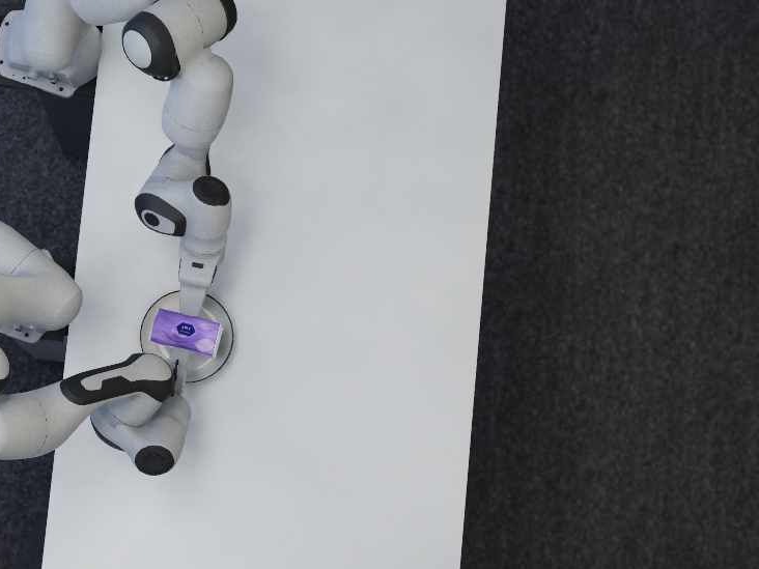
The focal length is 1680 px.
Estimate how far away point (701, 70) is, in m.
4.124
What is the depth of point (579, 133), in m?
4.102
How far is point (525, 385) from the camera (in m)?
4.023
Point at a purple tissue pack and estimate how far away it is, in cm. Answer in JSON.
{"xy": [175, 330], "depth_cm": 315.8}
